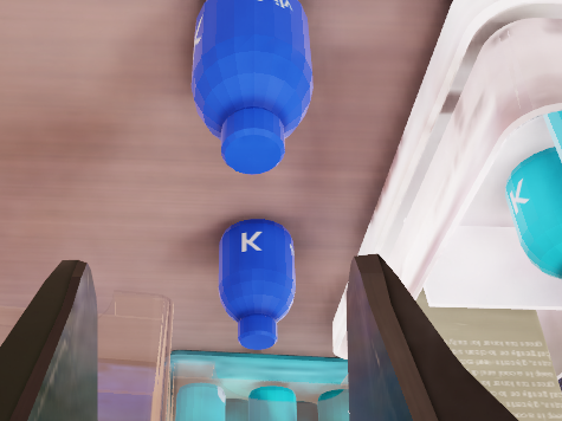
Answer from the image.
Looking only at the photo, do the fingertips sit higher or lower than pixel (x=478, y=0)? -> lower
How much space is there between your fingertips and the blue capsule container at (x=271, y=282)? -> 8.3 cm
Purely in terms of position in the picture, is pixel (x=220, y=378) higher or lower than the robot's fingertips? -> lower
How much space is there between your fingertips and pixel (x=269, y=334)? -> 8.1 cm
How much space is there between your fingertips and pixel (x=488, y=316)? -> 13.7 cm
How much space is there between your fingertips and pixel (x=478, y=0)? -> 8.5 cm
